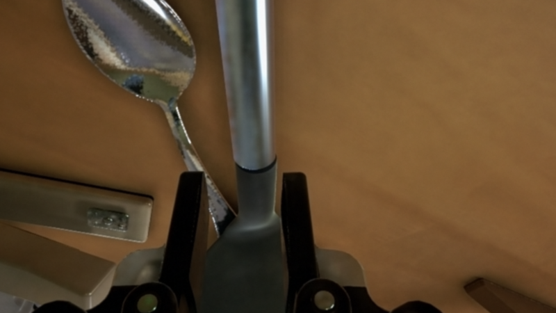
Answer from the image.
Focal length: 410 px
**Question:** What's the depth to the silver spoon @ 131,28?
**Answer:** ~5.9 inches.

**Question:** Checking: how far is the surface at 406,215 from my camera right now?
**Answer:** ~9.3 inches.

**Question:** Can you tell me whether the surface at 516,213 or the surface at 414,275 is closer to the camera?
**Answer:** The surface at 516,213.

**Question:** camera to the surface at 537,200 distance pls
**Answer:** ~9.1 inches.

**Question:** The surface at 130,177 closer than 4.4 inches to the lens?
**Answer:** No.

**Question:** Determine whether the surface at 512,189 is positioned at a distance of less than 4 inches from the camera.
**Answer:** No.

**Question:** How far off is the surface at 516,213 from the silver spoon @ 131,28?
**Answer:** ~8.8 inches.

